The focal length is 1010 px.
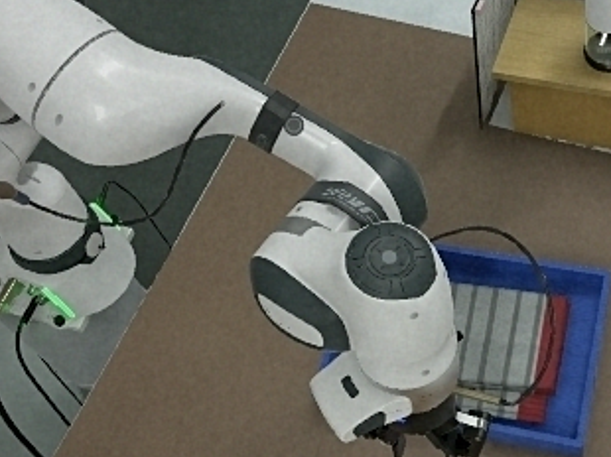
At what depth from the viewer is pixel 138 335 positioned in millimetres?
1351

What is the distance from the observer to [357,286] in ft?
2.528

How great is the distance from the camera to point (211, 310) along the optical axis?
134.5 cm

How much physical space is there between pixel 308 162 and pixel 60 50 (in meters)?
0.229

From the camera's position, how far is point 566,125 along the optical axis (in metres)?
1.311

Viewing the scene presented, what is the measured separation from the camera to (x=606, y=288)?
3.883ft

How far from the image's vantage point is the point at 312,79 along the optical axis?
1.503m

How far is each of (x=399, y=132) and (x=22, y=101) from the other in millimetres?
664

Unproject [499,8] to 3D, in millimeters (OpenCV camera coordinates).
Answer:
(258, -292, 1312)

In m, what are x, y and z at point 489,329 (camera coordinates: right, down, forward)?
(0.223, 0.122, 1.213)

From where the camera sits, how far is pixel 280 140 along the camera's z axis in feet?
2.967

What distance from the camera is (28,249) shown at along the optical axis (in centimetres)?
139.5
